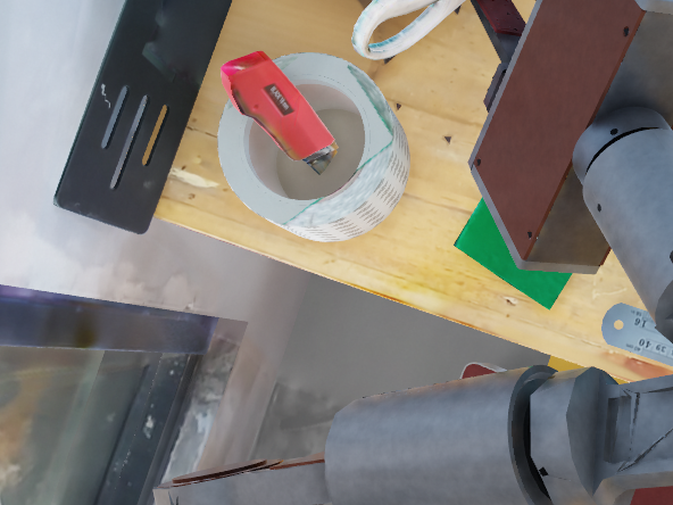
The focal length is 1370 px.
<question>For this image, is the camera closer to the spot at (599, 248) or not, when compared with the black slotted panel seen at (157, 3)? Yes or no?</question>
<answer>yes</answer>
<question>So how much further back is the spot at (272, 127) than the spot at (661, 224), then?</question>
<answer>approx. 29.4 centimetres</answer>
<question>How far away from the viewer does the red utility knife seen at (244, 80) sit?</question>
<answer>approx. 79.0 centimetres</answer>
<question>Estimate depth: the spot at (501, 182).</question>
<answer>approx. 67.8 centimetres</answer>
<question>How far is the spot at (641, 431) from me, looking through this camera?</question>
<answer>approx. 58.2 centimetres</answer>
